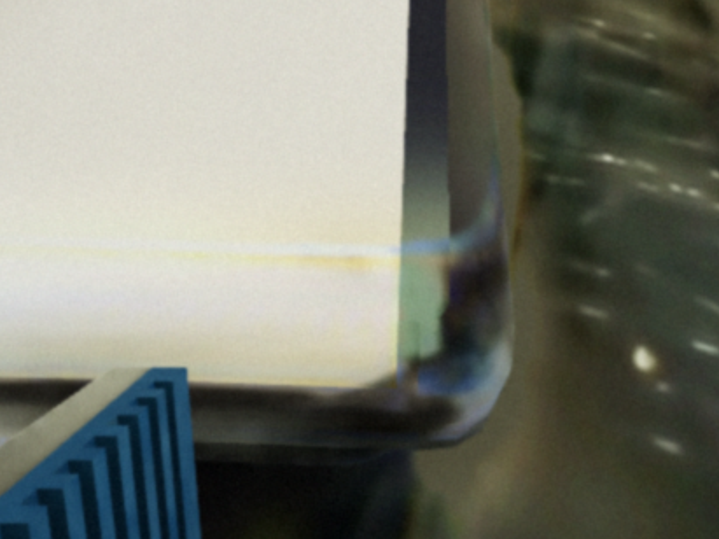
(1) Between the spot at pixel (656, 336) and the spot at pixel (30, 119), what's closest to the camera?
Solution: spot at pixel (30, 119)
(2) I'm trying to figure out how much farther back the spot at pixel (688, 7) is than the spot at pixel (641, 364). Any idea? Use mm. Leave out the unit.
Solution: 97
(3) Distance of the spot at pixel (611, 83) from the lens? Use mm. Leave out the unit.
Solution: 283
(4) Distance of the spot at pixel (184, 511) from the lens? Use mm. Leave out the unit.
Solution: 69
